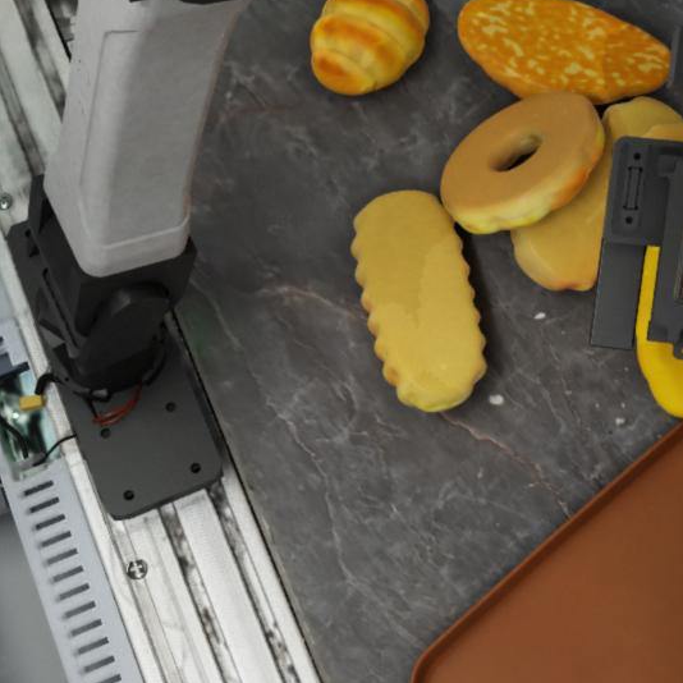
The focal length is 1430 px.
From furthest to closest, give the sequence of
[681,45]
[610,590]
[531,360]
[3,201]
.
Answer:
[3,201] > [531,360] > [610,590] > [681,45]

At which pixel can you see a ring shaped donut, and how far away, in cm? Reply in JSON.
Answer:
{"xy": [493, 151], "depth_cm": 86.0}

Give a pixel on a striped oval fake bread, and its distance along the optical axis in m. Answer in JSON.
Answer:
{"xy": [361, 45], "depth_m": 0.890}

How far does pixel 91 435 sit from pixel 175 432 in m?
0.048

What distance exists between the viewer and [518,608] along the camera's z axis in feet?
2.562

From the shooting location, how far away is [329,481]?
2.688 ft

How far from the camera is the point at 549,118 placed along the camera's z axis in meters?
0.848

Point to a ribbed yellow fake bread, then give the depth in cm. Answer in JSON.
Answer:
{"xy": [408, 287], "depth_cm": 82.0}

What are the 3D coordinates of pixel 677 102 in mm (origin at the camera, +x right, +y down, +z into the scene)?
(211, -150, 905)

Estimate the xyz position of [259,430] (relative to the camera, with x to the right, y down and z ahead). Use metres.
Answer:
(-0.048, 0.052, 0.833)

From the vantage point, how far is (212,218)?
2.914ft

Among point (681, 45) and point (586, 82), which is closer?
point (681, 45)

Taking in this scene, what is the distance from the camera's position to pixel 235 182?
0.897 metres

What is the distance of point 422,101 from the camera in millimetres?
914

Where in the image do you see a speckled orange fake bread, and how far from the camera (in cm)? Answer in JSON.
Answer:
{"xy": [518, 53], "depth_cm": 88.1}

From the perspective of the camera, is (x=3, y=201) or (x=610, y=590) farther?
(x=3, y=201)

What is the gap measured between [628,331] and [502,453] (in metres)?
0.152

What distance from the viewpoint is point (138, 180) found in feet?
2.146

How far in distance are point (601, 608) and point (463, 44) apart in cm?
35.4

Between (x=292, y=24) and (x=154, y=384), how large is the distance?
269 millimetres

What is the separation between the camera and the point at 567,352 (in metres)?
0.843
